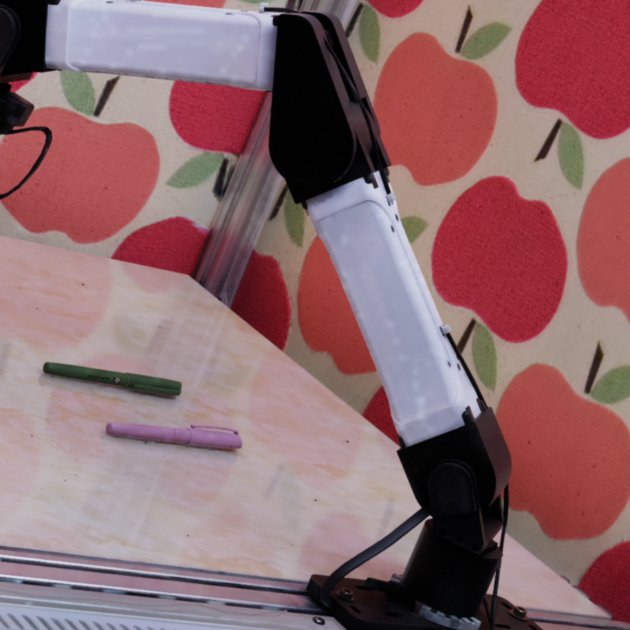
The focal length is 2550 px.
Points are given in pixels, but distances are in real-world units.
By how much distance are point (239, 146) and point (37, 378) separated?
62.4 centimetres

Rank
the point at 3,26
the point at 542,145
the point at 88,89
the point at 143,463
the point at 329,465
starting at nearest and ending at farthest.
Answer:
the point at 3,26, the point at 143,463, the point at 329,465, the point at 542,145, the point at 88,89

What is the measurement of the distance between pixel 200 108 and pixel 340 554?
75.1 cm

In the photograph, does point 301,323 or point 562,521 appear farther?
point 301,323

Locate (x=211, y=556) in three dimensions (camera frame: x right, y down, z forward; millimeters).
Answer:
(-75, 175, 1847)

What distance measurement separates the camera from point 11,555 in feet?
5.582

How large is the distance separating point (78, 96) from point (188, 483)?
64.1 centimetres

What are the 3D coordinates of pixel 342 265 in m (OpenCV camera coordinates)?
(0.020, -0.036, 1.849)

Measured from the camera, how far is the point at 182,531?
1874 mm

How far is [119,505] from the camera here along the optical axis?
6.146ft

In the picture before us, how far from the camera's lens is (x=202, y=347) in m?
2.365

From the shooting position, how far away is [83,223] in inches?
100.92

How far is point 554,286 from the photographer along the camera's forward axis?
2.291m

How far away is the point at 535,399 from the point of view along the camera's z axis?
7.509 ft

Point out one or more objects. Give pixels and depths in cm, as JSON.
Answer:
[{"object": "dark green pen cap", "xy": [165, 387], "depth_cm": 216.5}, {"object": "pink pen cap", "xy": [212, 438], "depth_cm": 207.8}]

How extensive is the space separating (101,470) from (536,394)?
1.676ft

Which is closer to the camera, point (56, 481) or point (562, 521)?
point (56, 481)

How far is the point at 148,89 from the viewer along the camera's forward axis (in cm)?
254.5
